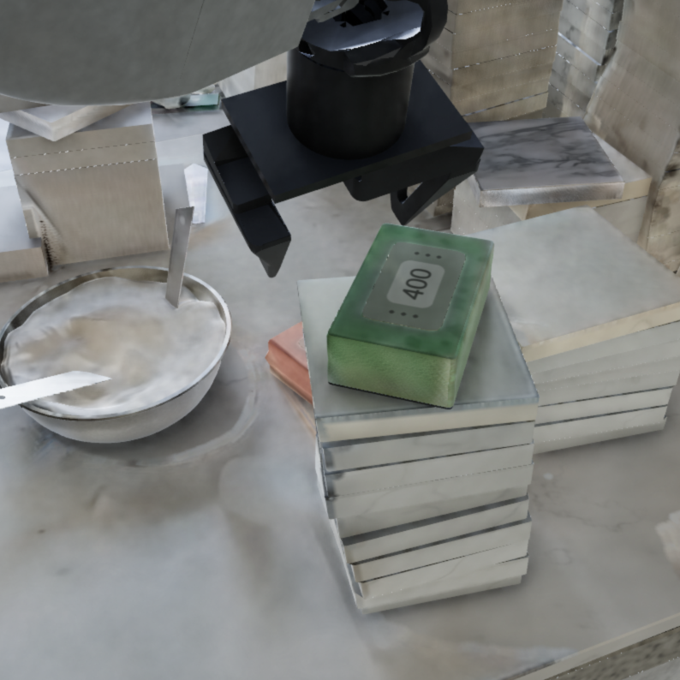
Prompt: the point at (255, 299) further than 50 centimetres from cam
(Y/N)
Response: Y

Prompt: More than 110 centimetres between the camera and the point at (665, 348)? (Y/N)
Response: N

Prompt: Checking: how far is the point at (568, 259) from my camera right now? Report lengths in centimeters. Roughly is fine. Don't use digits.
Response: Fifty-six centimetres

Prompt: Depth of the green sanding block near (422, 276) from the viewer? Report lengths in centimeters. Roughly is fine. Don't use digits.
Response: Forty-four centimetres

Prompt: Could you estimate how far the veined marble tile near (548, 144) is from the camera? Report lengths in centimeters. Roughly is fine. Don't use digits.
Response: Sixty-eight centimetres

Prompt: the depth at the point at (579, 156)? Report lengths in centimeters. Roughly is fine. Don't use digits.
Response: Sixty-seven centimetres

